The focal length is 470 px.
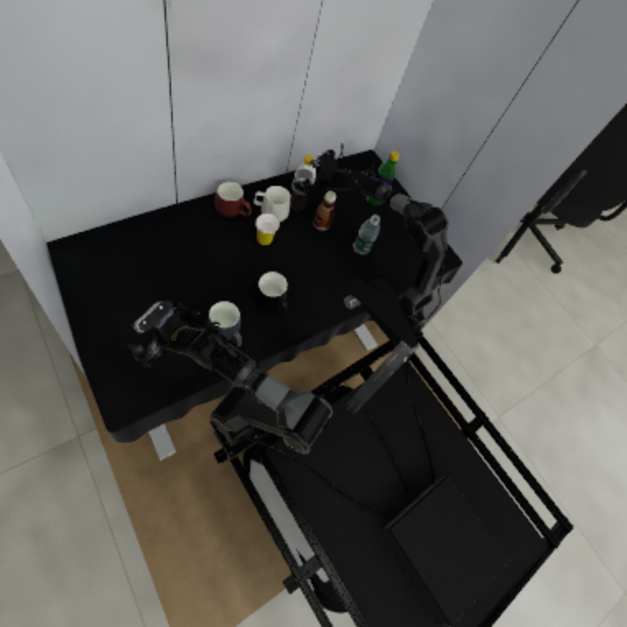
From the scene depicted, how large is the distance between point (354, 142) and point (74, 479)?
1.60 meters

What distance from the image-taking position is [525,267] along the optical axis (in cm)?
269.3

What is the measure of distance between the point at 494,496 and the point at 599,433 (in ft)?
4.24

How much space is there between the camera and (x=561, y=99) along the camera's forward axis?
1088 millimetres

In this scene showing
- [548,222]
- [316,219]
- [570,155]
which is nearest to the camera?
[570,155]

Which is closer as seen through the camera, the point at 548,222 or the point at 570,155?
the point at 570,155

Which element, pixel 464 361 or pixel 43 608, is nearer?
pixel 43 608

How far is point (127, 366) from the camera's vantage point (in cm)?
128.3

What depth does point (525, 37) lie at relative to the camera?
43.16 inches

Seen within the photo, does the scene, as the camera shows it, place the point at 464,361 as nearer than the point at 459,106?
No

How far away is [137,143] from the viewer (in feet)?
4.03

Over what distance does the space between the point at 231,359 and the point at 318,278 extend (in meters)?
0.63

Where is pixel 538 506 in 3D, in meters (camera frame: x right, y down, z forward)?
(0.981, 0.808, 2.104)

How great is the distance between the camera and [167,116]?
119.3cm

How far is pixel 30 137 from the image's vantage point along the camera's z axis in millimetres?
1065

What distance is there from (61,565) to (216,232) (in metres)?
1.22

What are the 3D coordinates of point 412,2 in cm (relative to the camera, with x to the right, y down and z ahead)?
(28.9, -91.4, 125.3)

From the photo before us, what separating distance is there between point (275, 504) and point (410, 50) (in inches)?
62.09

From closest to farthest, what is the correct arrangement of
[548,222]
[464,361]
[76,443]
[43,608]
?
[43,608] → [76,443] → [464,361] → [548,222]

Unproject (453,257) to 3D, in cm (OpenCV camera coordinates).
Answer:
(50.6, -21.3, 165.1)

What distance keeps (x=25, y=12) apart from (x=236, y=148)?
0.67 metres

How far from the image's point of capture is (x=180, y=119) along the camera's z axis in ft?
4.02

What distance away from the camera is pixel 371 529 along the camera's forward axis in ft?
4.20
